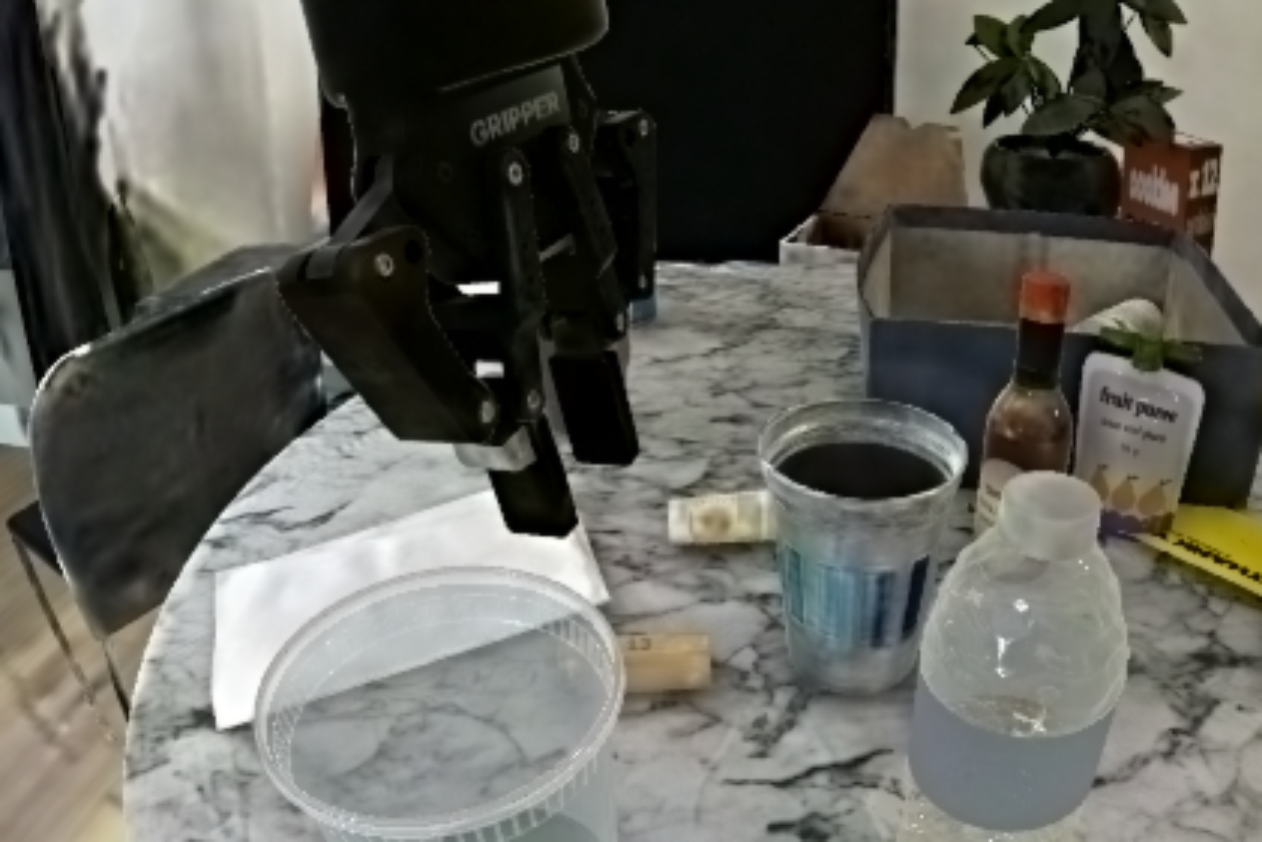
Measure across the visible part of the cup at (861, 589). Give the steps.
Physical span ≈ 14.5 cm
Opposite edges: (861, 399), (861, 694)
Span in the image = 694 - 399 = 295 px
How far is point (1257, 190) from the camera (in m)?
1.360
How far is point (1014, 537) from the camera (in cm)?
24.3
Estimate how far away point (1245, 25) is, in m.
1.237
